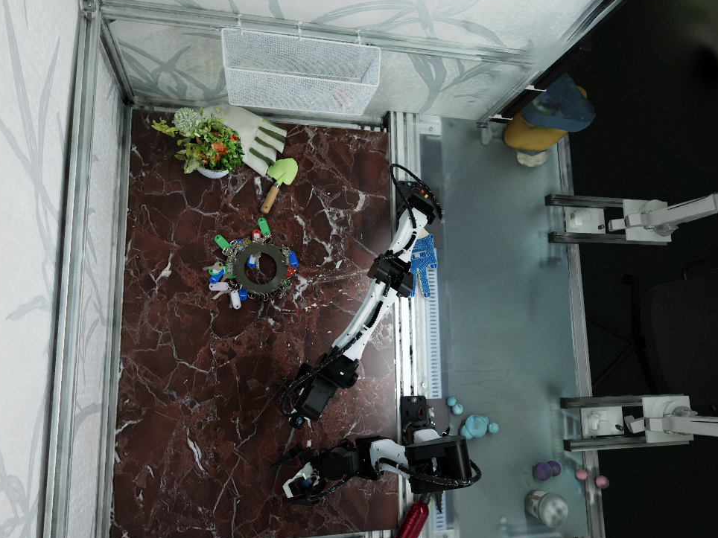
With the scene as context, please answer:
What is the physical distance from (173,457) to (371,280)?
675mm

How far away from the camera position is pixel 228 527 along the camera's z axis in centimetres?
130.9

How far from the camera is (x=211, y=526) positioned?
51.21 inches

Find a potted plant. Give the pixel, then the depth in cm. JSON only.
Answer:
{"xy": [205, 154], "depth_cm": 129.8}

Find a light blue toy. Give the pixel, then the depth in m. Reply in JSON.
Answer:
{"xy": [478, 426], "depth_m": 1.433}

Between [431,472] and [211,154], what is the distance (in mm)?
855

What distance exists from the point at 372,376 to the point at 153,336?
22.52 inches

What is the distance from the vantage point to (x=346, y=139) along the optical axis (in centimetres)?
155.5

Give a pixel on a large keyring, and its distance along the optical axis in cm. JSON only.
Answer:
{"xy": [253, 256], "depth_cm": 142.8}

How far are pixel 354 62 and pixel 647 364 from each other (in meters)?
1.958

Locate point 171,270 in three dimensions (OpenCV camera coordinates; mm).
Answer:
(-480, 4, 1378)

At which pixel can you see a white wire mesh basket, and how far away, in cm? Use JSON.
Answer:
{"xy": [366, 100], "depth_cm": 127.5}

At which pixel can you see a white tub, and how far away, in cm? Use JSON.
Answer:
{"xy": [554, 504], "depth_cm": 141.8}

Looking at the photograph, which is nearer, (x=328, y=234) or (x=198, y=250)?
(x=198, y=250)

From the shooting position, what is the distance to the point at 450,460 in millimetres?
1050

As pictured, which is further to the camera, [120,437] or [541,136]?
[541,136]

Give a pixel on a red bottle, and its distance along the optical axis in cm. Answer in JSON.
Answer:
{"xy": [419, 514], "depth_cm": 137.2}

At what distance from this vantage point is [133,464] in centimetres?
128.3

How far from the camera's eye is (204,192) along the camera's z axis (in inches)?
56.38

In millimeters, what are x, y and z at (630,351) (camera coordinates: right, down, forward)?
(1210, 369, 2397)

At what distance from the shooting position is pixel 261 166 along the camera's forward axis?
1465mm

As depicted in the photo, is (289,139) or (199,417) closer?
(199,417)

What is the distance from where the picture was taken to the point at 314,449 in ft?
4.555
